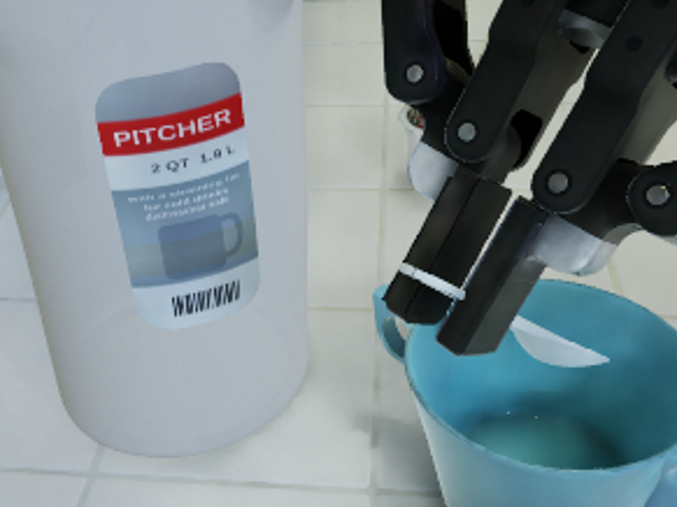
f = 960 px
1. Not the pixel distance, the real one: how far is the white translucent container located at (112,50) from the surface at (366,19) in m?
0.524
2. Not the pixel distance, the real one: how far is the surface at (564,217) from the surface at (664,231) in m?
0.022
3. Not the pixel distance, the real one: how far is the surface at (524,19) from the surface at (573,312) in m?
0.193
4. Not the pixel distance, the real one: how far is the surface at (394,89) from the surface at (143,108) in m?
0.103
5. Which is the more faraway one, the white translucent container located at (112,50) or the surface at (394,89)?
white translucent container located at (112,50)
6. What is the depth value of the surface at (573,312) in m?
0.377
